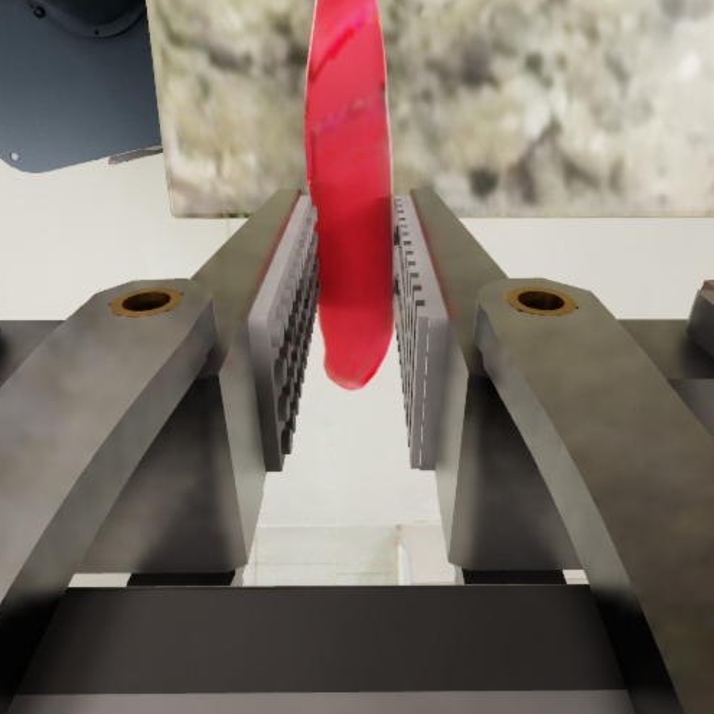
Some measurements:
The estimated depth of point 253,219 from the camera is 0.084 meters.
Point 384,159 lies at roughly 0.103 meters from the camera.
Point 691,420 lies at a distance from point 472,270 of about 0.037 meters.
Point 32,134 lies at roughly 0.896 meters from the camera.
